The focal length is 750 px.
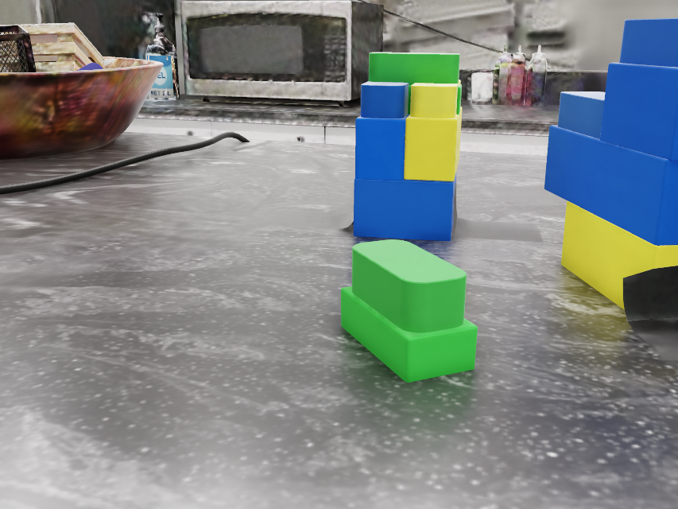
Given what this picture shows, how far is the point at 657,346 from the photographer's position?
0.316m

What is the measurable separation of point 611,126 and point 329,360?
185mm

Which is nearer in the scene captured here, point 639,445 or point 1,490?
point 1,490

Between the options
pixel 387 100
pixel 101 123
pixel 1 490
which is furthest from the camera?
pixel 101 123

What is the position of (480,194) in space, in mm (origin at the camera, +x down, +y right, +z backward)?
(-50, 117, -616)

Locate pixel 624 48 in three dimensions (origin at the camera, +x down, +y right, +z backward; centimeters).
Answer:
(-9.9, 13.6, -35.4)

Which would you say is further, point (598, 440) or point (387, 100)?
point (387, 100)

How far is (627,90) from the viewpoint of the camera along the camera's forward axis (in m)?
0.349

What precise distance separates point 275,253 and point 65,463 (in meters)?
0.232

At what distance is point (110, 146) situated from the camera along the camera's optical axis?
852 millimetres

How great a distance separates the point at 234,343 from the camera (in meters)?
0.319

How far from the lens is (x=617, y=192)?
0.361 m

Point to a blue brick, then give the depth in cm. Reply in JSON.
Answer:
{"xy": [373, 215], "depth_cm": 48.1}

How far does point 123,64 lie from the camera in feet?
3.135

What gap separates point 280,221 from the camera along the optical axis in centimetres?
52.3

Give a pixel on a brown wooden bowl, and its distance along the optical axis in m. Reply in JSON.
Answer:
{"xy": [110, 97], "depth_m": 0.765}

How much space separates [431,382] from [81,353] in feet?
0.471

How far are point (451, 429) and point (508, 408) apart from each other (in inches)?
1.07

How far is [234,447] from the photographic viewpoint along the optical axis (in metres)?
0.239

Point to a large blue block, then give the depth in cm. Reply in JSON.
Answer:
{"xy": [639, 198], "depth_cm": 34.1}
